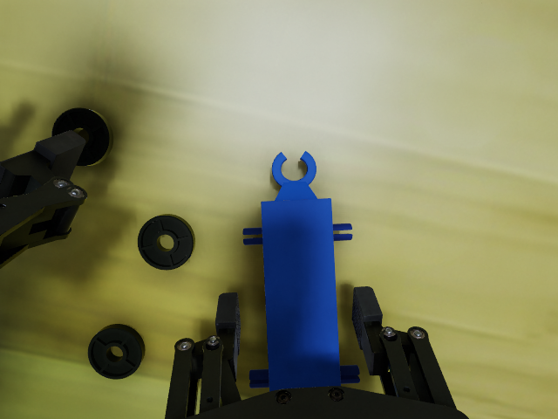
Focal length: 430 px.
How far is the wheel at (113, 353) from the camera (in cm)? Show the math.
Real size ≈ 2.7 cm
Opposite edges: (96, 371), (136, 331)
Apparent size = √((136 − 96)² + (371 − 331)²) = 57 px
Depth = focal length × real size / apparent size = 430 × 2.7 / 57 = 20.4 cm
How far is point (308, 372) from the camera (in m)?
0.18
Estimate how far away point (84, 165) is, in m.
0.20
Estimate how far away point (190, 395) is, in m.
0.15
